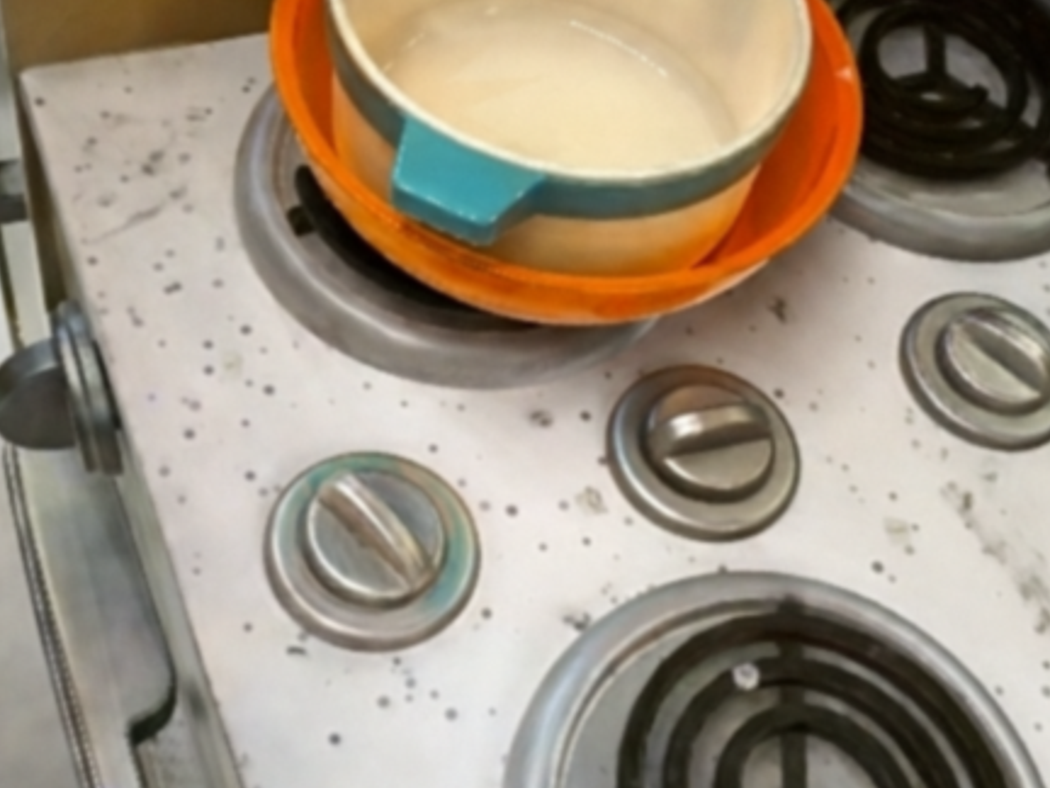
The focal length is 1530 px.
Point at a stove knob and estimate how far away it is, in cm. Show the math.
Position in the image: (397, 563)
Edge pixels: (298, 539), (449, 539)
Size in pixels = 449 − 298 = 151 px
Actual size ≈ 3.7 cm
Distance = focal length × actual size ÷ size in pixels = 1530 × 3.7 ÷ 151 = 37.5 cm
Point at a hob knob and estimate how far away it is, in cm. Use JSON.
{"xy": [973, 344], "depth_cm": 44.0}
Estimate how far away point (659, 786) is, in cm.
35.4
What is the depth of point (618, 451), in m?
0.41
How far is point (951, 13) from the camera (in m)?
0.51
